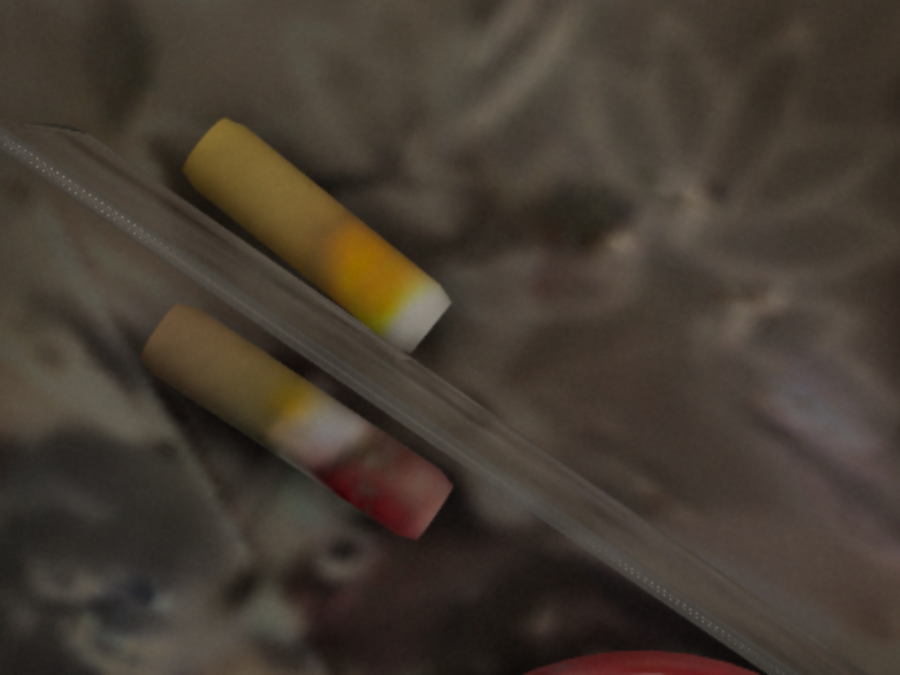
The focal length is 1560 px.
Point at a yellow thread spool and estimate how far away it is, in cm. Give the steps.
Location: (247, 184)
Edge pixels: (200, 141), (432, 327)
Span in pixels = sqrt((432 - 200)^2 + (327 - 141)^2) = 297 px
Actual span: about 2.1 cm
Distance = focal length * actual span / span in pixels = 1560 * 2.1 / 297 = 11.0 cm
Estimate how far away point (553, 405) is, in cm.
12.4
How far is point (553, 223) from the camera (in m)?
0.121
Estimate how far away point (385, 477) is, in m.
0.116
